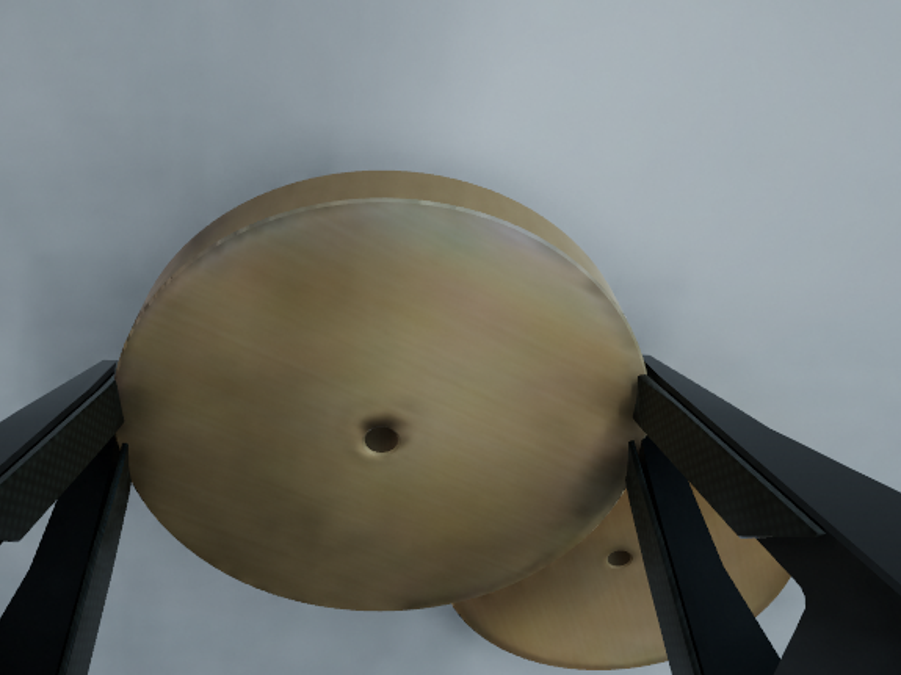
How much jaw opening does the light wooden disc seen at (405,381) require?
A. 177 mm B. 123 mm C. 85 mm D. 59 mm

C

